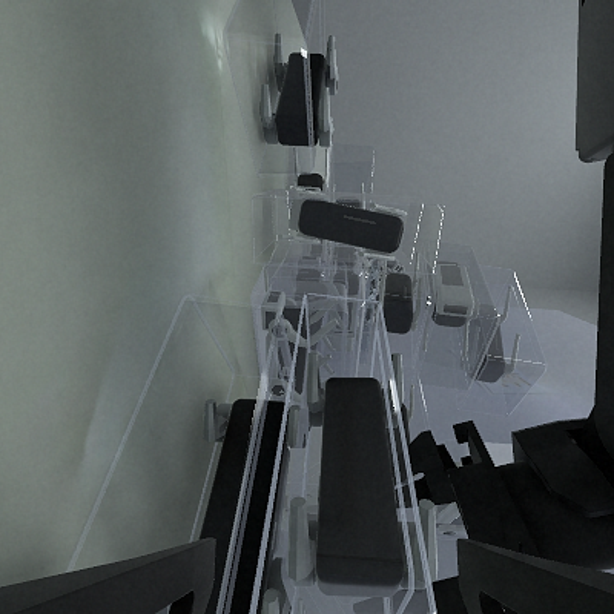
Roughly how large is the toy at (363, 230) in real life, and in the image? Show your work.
Physical size ≈ 15.7 cm
Edges: (251, 224), (440, 235)
Size in the image = sqrt((440 - 251)^2 + (235 - 224)^2) = 189 px
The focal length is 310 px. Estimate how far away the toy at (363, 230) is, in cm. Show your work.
Depth = focal length * physical size / size in the image = 310 * 15.7 / 189 = 25.8 cm
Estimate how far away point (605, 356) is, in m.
0.16
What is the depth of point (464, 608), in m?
0.14
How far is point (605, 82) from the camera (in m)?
0.14
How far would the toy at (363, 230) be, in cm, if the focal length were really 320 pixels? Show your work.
Depth = focal length * physical size / size in the image = 320 * 15.7 / 189 = 26.6 cm
